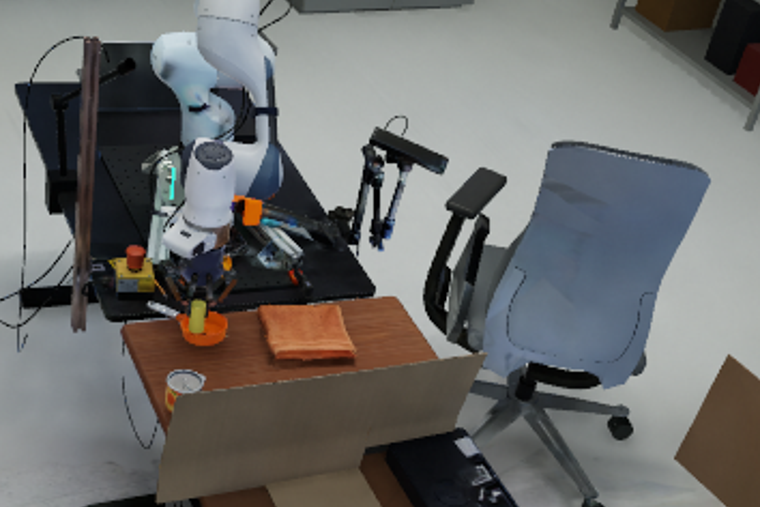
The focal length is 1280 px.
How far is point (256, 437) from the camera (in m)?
2.300
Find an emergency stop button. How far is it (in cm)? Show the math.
Location: (132, 284)
Opposite edges: (128, 247), (128, 300)
Apparent size = 300 - 247 = 53 px
Physical size: about 10.9 cm
Depth = focal length * physical size / apparent size = 1280 * 10.9 / 53 = 263.2 cm
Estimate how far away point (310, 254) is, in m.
2.896
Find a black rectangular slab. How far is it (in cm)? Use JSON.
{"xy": [481, 503], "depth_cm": 241.8}
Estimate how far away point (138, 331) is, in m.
2.479
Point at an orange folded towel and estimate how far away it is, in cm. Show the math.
Location: (282, 331)
Opposite edges: (264, 332), (345, 332)
Apparent size = 345 - 264 = 81 px
Physical size: about 16.7 cm
Depth = focal length * physical size / apparent size = 1280 * 16.7 / 81 = 263.9 cm
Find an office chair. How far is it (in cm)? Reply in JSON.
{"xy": [623, 235], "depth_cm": 289.5}
